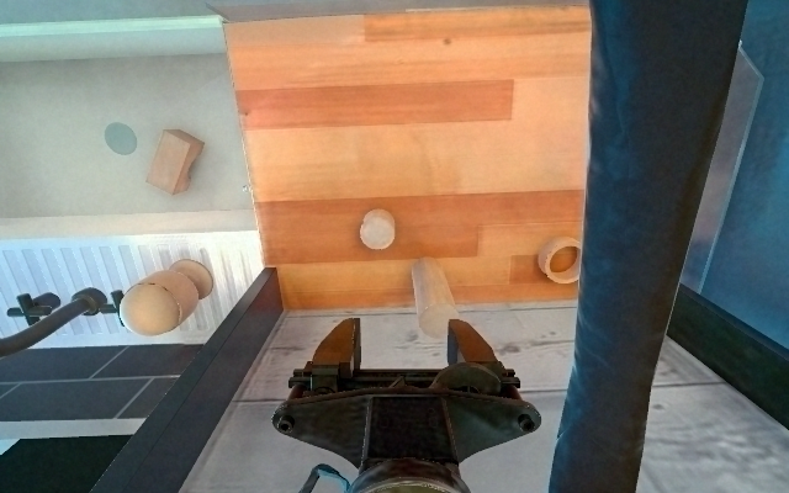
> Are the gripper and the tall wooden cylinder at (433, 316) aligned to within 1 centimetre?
No
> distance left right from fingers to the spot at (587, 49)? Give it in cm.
Right: 14.5 centimetres
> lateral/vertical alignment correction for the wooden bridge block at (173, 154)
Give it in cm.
Left: 23.0 centimetres / up: 10.9 centimetres
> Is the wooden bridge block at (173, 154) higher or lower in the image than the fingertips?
Higher
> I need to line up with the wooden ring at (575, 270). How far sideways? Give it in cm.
Right: 16.2 centimetres
